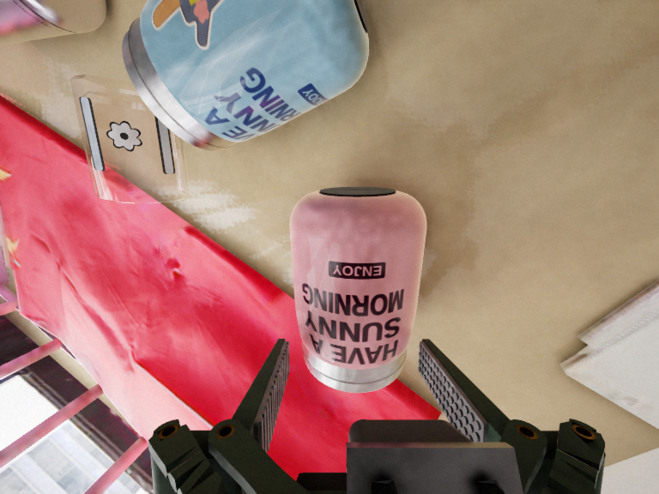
Q: Distance between the pink tumbler at (341, 339) and the clear cup at (149, 160) please
A: 196mm.
Q: Distance between pixel (589, 251) and pixel (410, 202) please
A: 125mm.
Q: Distance between pixel (486, 159) and pixel (346, 431) please
A: 275mm.
Q: Distance between pixel (384, 308) and pixel (390, 80) please
A: 145mm.
Q: Taking 100mm as the threshold, is pixel (589, 251) beyond it from the camera?
A: Yes.
Q: Estimate how far from the lens the pink tumbler at (341, 339) is.
A: 134mm.
